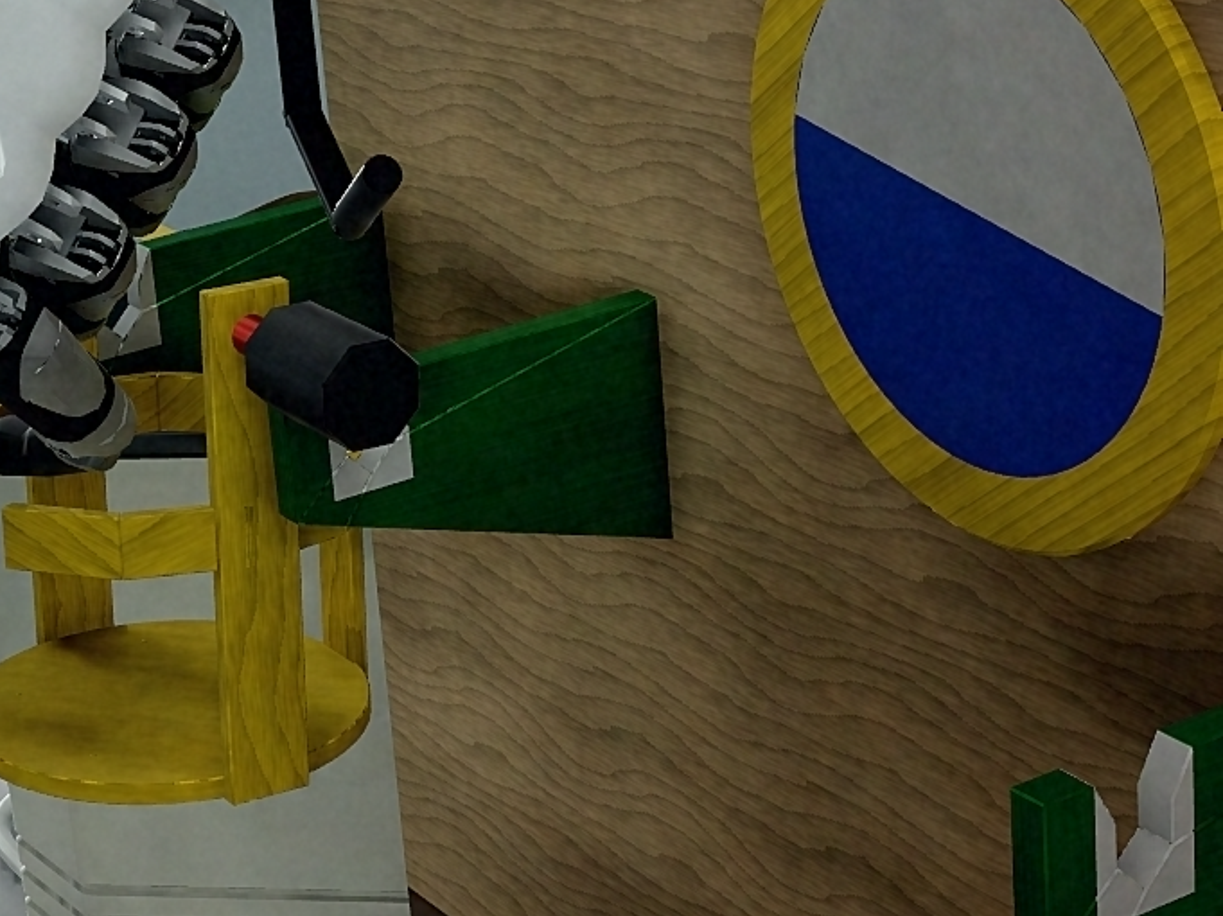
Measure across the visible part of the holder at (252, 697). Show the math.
True size ≈ 9.2 cm
Opposite edges: (150, 804), (233, 283)
Apparent size = sqrt((233 - 150)^2 + (804 - 283)^2) = 528 px
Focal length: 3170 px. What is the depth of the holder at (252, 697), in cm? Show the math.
Distance from the camera = focal length * true size / apparent size = 3170 * 9.2 / 528 = 55.2 cm
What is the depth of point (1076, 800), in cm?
36.1
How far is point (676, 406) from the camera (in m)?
0.544
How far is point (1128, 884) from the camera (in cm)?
36.8
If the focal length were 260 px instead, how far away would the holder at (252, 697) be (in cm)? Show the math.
Distance from the camera = focal length * true size / apparent size = 260 * 9.2 / 528 = 4.5 cm
